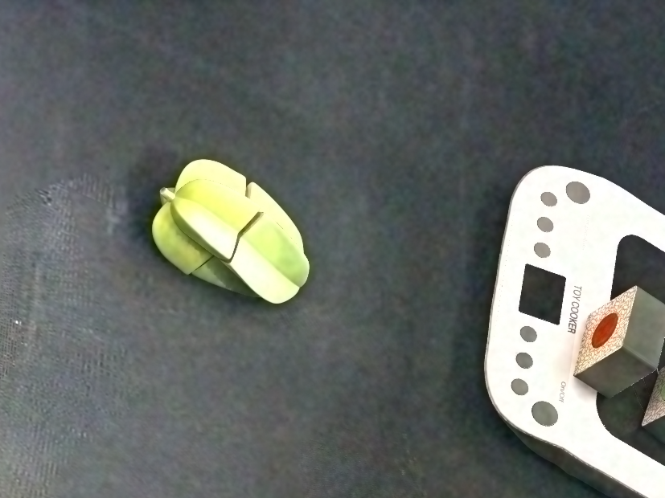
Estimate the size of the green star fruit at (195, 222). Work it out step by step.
Actual size ≈ 4.8 cm
Edges: (171, 263), (229, 167)
Size in pixels = √((229 − 171)² + (263 − 167)²) = 112 px
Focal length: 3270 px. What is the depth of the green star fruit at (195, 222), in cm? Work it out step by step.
Depth = focal length × actual size / size in pixels = 3270 × 4.8 / 112 = 140.1 cm
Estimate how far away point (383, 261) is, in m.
1.49
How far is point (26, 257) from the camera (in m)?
1.36
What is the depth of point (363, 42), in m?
1.53
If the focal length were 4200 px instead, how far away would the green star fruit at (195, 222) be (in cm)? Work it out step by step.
Depth = focal length × actual size / size in pixels = 4200 × 4.8 / 112 = 180.0 cm
